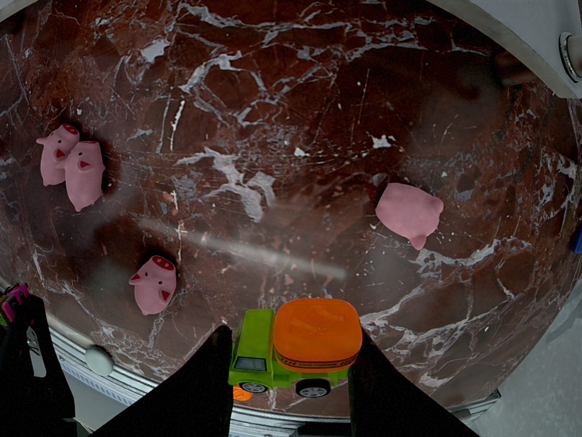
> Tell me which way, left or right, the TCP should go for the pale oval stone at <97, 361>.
left
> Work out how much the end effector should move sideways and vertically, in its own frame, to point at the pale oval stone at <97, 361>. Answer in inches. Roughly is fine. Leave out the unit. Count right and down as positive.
(-9, 6)
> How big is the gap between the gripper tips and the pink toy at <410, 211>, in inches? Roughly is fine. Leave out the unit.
4
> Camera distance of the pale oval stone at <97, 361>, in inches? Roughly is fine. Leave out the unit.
8
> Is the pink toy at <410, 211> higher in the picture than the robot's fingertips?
yes
